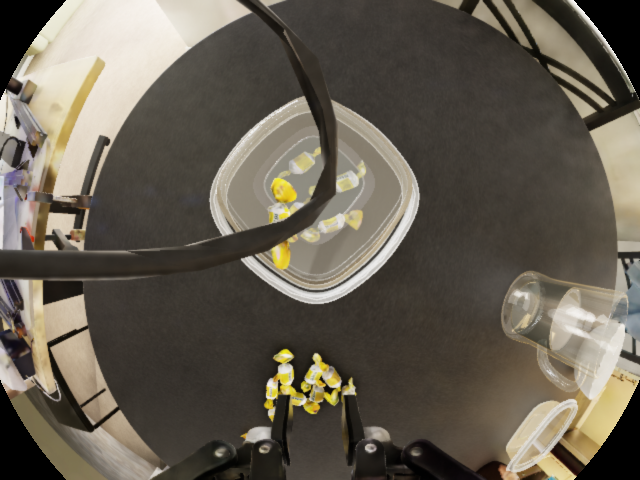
Operator: Is the clear glass mug at column 550, row 305 sitting left or right of the fingertips?
Robot: right
Operator: The yellow wrapped candy at column 283, row 197 is the target. How far do I shift sideways and vertically to align (inches)?
Robot: left 0.9 inches and up 4.9 inches
Operator: does the spot at column 179, row 289 fall within 17 inches of gripper tips
Write 1 for yes and 0 for no.
Robot: 1
